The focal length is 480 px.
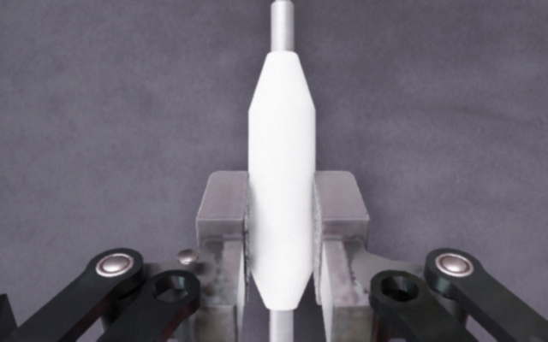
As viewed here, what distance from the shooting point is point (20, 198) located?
12.6 centimetres

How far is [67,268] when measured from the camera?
125mm

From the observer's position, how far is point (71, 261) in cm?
12.6

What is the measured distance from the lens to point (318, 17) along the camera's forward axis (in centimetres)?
12.9

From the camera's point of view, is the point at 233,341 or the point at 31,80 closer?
the point at 233,341

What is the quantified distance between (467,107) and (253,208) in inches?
2.84

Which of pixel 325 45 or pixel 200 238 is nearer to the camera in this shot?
pixel 200 238

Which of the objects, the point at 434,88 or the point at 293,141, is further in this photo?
the point at 434,88

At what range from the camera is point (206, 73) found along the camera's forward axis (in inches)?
5.05

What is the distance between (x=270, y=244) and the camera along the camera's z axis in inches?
3.40

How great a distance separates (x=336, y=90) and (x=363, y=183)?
26 millimetres

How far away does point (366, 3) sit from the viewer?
12.9 centimetres

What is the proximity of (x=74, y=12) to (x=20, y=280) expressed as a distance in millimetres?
73

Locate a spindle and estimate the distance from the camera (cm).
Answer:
[276, 91], 8.8 cm

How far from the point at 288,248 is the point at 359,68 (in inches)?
2.46

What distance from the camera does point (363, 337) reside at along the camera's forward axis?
0.221 feet

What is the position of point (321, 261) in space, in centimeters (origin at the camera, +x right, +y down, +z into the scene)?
(0.8, 1.5, 8.0)

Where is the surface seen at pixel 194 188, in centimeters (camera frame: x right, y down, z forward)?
(-2.1, 0.5, 12.7)
